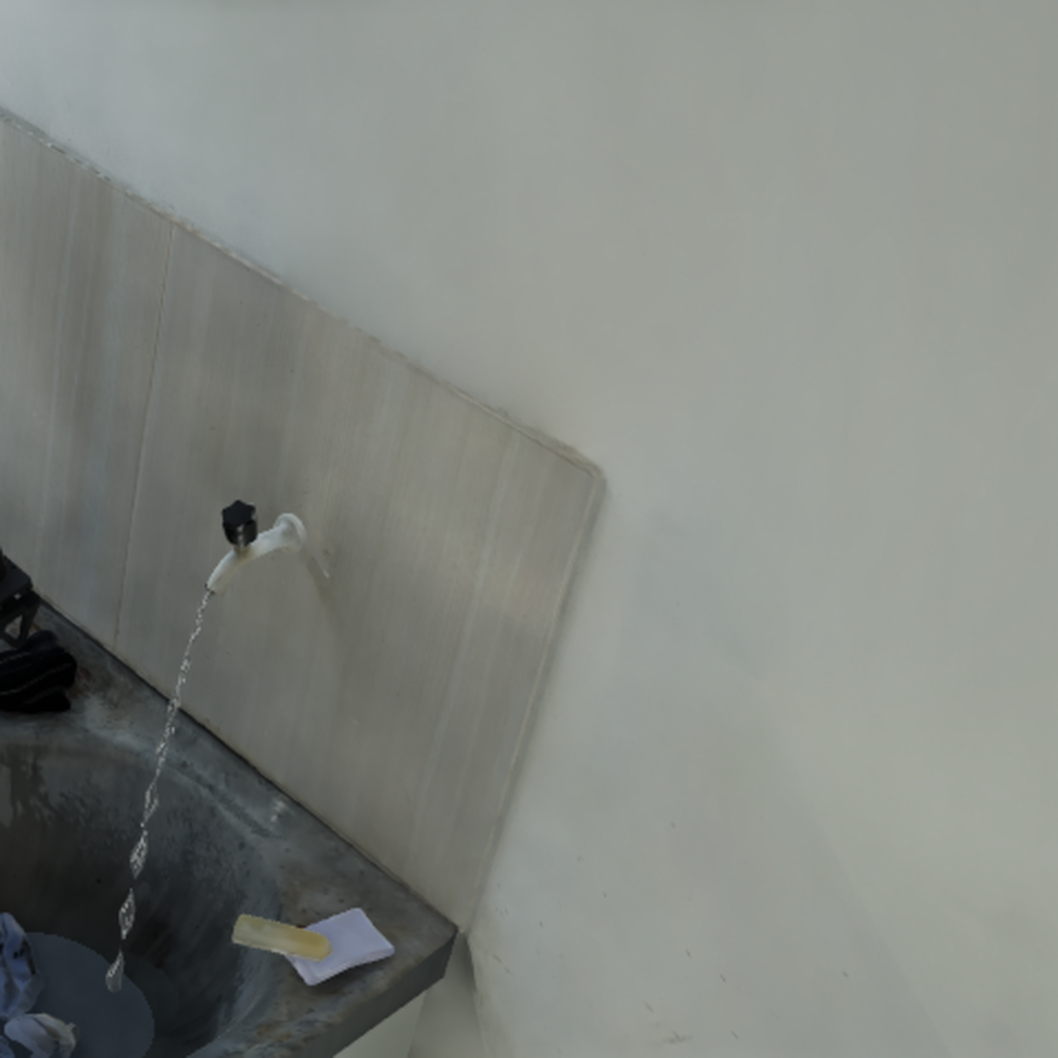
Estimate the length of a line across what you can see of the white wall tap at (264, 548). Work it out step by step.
Real size ~ 11.6 cm
Endpoints: (205, 585), (301, 526)
Apparent size = sqrt((301 - 205)**2 + (585 - 526)**2) = 113 px
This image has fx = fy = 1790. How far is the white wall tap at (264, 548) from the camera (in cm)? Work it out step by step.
Depth = focal length * real size / apparent size = 1790 * 11.6 / 113 = 183.8 cm
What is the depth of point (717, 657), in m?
1.50
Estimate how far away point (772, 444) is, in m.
1.40
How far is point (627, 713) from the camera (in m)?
1.59
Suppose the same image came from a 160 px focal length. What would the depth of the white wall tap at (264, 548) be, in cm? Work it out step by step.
Depth = focal length * real size / apparent size = 160 * 11.6 / 113 = 16.4 cm
